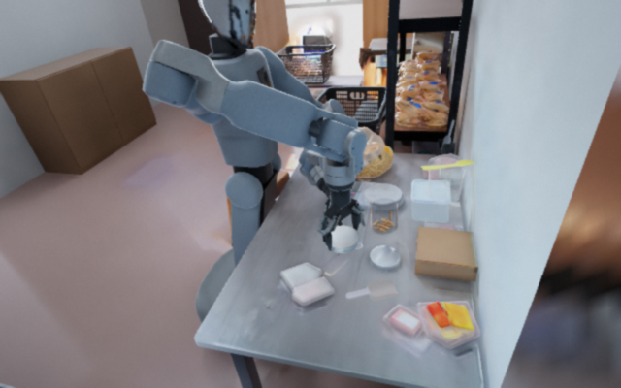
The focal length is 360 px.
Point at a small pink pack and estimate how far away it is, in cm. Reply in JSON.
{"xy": [400, 312], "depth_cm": 92.1}
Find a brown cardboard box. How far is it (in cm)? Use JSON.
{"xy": [435, 261], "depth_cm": 101.8}
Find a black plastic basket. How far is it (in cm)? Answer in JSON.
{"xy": [329, 91], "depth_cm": 243.7}
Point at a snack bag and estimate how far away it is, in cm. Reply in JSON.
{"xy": [404, 110], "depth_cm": 168.0}
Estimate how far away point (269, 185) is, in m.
1.421
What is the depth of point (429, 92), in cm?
168.9
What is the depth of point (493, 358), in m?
0.773
